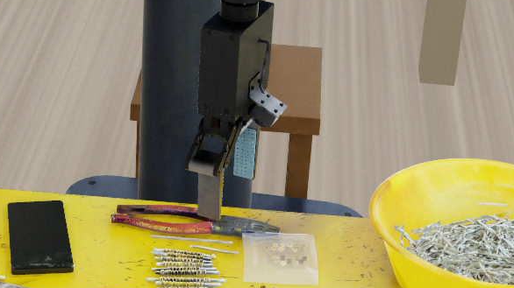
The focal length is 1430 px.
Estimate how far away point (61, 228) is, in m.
1.681
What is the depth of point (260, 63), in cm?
143.0
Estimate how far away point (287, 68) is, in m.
2.403
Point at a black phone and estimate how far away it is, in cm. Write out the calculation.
Location: (31, 230)
Opposite edges: (8, 239), (69, 235)
Apparent size = √((69 − 8)² + (239 − 235)²) = 61 px
Physical size ≈ 7.0 cm
Distance = focal length × physical size / apparent size = 1430 × 7.0 / 61 = 164.1 cm
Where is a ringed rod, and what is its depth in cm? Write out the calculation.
Location: (185, 279)
Opposite edges: (146, 279), (225, 281)
Apparent size = √((225 − 146)² + (281 − 279)²) = 79 px
Physical size ≈ 8.8 cm
Distance = focal length × physical size / apparent size = 1430 × 8.8 / 79 = 159.3 cm
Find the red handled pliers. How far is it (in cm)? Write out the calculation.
Location: (230, 225)
Opposite edges: (110, 217), (268, 223)
Apparent size = √((268 − 110)² + (223 − 217)²) = 158 px
Physical size ≈ 18.8 cm
Distance = focal length × physical size / apparent size = 1430 × 18.8 / 158 = 170.2 cm
